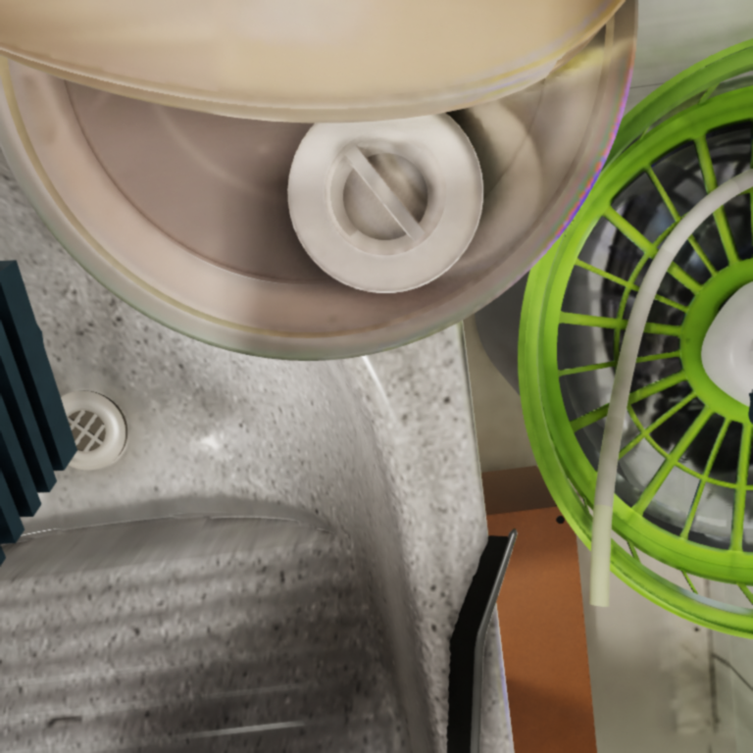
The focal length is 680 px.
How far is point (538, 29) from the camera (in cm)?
9.5
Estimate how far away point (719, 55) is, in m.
0.468
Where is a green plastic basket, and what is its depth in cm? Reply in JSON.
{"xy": [544, 438], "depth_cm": 50.7}
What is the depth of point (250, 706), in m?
0.396
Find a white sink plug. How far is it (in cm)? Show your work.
Pixel: (382, 232)
Edge pixels: (290, 212), (483, 197)
Size in pixels = sqrt((483 - 290)**2 + (212 - 197)**2) = 194 px
Physical size ~ 3.5 cm
Distance = focal length * physical size / size in pixels = 680 * 3.5 / 194 = 12.3 cm
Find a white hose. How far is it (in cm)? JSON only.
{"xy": [622, 377], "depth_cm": 54.5}
